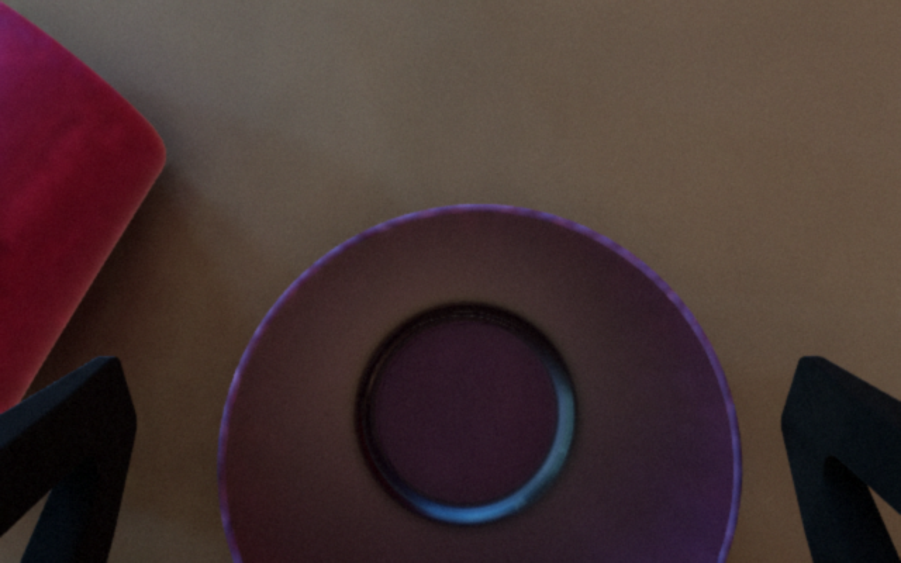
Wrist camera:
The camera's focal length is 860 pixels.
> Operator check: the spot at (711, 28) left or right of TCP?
right
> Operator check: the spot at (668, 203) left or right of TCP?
right
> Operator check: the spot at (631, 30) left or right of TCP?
right
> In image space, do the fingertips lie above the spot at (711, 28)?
nope
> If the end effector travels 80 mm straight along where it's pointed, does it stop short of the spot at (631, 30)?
yep
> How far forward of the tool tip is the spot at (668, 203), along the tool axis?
about 91 mm
